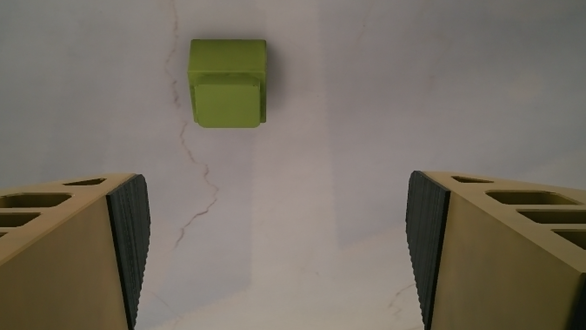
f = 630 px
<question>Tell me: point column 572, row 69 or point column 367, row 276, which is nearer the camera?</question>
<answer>Point column 572, row 69.</answer>
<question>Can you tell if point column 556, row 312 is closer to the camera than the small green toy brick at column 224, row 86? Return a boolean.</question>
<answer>True</answer>
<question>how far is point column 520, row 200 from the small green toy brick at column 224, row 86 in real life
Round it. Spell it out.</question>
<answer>Seventeen centimetres.</answer>
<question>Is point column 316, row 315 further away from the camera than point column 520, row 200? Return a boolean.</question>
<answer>True</answer>
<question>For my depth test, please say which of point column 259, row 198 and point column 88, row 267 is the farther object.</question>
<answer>Point column 259, row 198.</answer>
